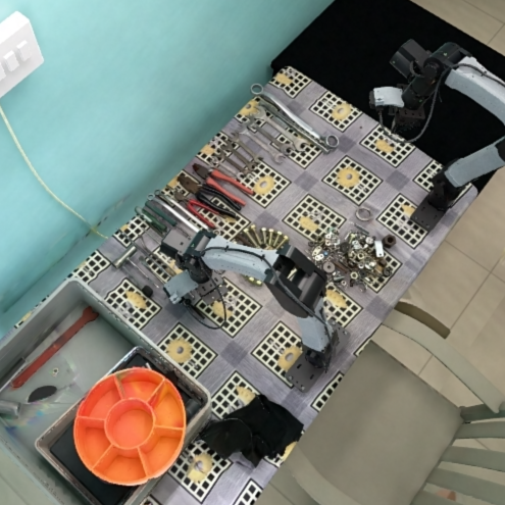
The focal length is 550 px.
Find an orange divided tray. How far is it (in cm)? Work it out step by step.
Position in the image: (115, 426)
Edges: (129, 368), (129, 485)
Span in pixels = 485 - 368 = 117 px
Real span: about 24.2 cm
Depth = focal length * real span / span in pixels = 550 * 24.2 / 117 = 113.8 cm
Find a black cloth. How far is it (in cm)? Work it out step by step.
Position in the image: (268, 428)
Edges: (228, 413), (276, 457)
Span in pixels = sqrt((276 - 228)^2 + (457 - 413)^2) = 65 px
Real span: about 15.1 cm
Depth = focal length * real span / span in pixels = 550 * 15.1 / 65 = 127.8 cm
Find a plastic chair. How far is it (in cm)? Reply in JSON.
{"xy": [382, 433], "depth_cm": 158.5}
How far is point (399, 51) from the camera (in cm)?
131.1
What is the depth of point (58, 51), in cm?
101.5
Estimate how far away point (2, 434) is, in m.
1.241
